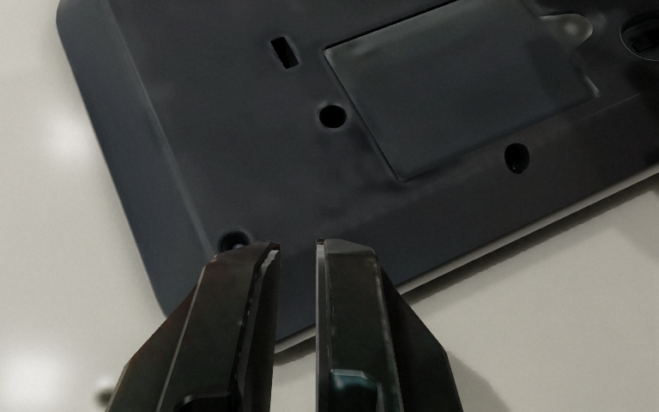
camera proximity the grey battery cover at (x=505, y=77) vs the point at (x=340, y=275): the point at (x=340, y=275)
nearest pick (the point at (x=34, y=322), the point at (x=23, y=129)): the point at (x=34, y=322)
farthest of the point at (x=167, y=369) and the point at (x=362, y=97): the point at (x=362, y=97)
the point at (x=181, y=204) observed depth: 145 mm
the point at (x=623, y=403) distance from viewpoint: 147 mm
